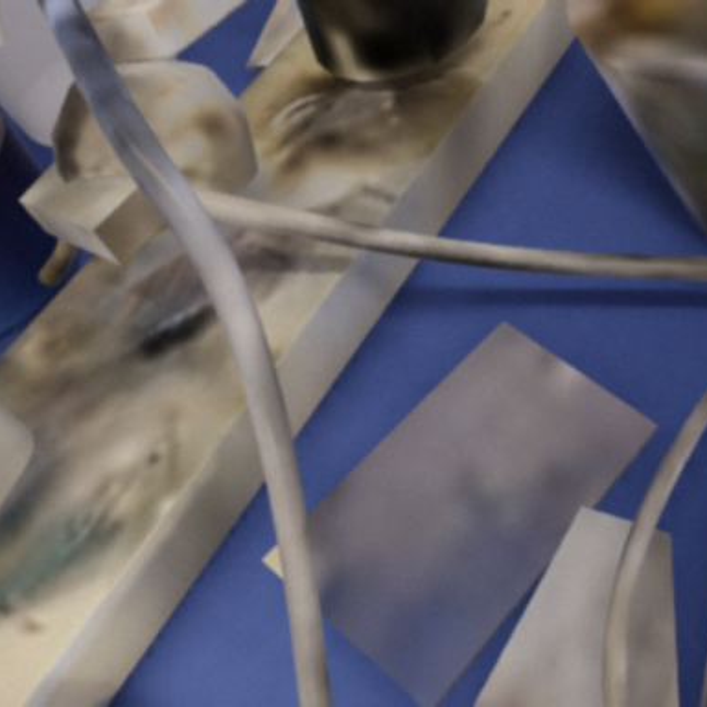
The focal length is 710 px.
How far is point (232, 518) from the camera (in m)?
0.143
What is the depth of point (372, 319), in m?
0.166
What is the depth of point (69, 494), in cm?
13.0
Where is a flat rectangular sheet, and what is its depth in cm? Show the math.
Location: (483, 433)
Edge pixels: (349, 640), (568, 366)
Size in pixels = sqrt((568 - 349)^2 + (640 - 366)^2) = 351 px
Real size ≈ 6.9 cm
Distance from the camera = focal length * real size / size in pixels = 710 * 6.9 / 351 = 14.0 cm
